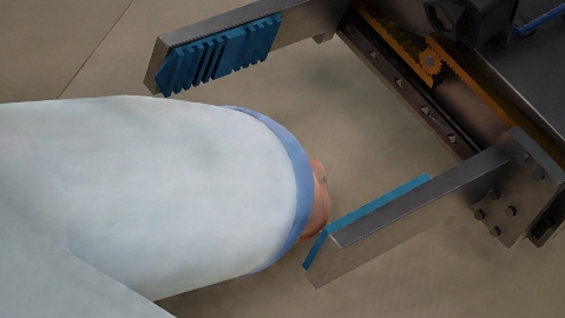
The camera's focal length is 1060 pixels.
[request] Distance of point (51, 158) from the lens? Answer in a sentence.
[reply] The camera is separated from point (51, 158) by 24.3 centimeters.
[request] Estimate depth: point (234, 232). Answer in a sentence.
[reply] In camera coordinates, point (234, 232) has a depth of 29.1 centimeters.
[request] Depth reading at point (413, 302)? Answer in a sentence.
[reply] Relative to the camera, point (413, 302) sits at a depth of 38.7 centimeters.
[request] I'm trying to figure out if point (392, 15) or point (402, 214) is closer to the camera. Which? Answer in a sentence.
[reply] Of point (402, 214) and point (392, 15), the one nearer the lens is point (402, 214).
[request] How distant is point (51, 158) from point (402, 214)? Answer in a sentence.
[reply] The segment joining point (402, 214) and point (51, 158) has a length of 11.8 centimeters.
